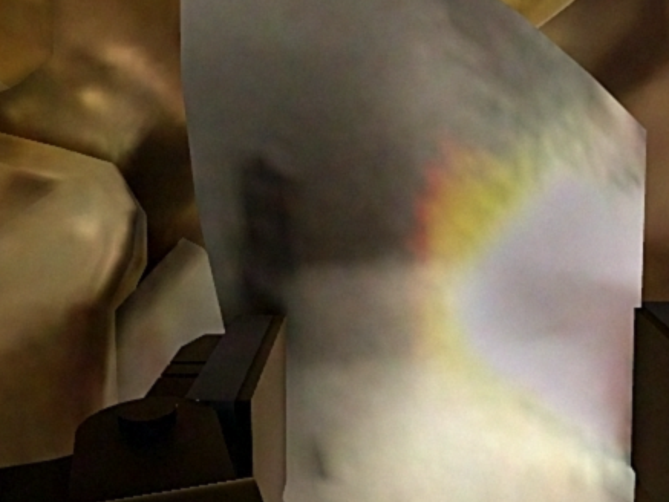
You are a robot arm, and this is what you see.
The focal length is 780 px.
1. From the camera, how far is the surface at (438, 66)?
That's 9.9 centimetres.
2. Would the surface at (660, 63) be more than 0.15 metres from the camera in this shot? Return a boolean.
true
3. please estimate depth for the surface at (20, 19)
Maybe 22.4 centimetres.
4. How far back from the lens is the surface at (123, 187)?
23.0 centimetres.
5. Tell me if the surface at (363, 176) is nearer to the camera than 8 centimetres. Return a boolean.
false
